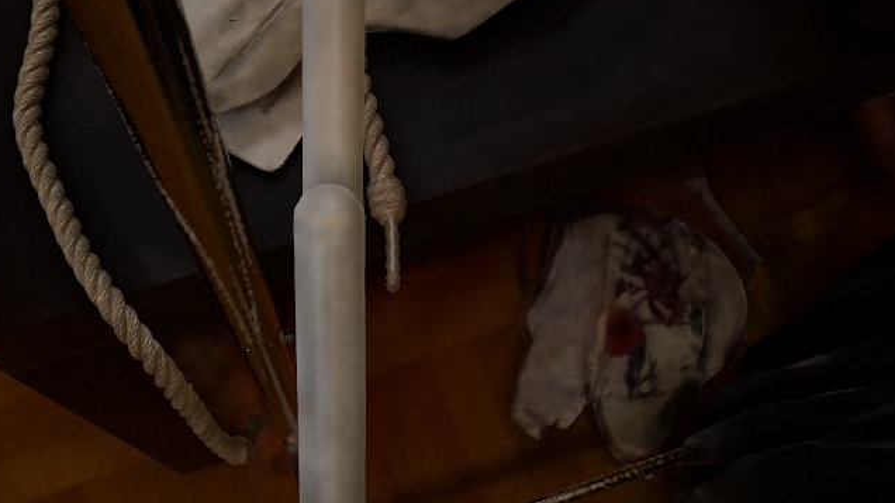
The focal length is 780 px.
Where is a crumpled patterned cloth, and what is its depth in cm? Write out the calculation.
Position in the image: (614, 320)
Endpoints: (598, 422), (671, 215)
Apparent size = √((671 − 598)² + (422 − 215)²) = 219 px
Actual size ≈ 22.4 cm
Depth = focal length × actual size / apparent size = 780 × 22.4 / 219 = 79.8 cm
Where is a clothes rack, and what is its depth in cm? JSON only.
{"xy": [147, 48], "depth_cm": 17.8}
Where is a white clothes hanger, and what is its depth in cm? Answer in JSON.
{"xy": [335, 69], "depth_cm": 8.2}
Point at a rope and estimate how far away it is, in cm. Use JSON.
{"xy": [168, 369], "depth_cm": 34.6}
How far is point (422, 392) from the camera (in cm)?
80.5
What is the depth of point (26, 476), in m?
0.78
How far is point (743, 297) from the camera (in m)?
0.77
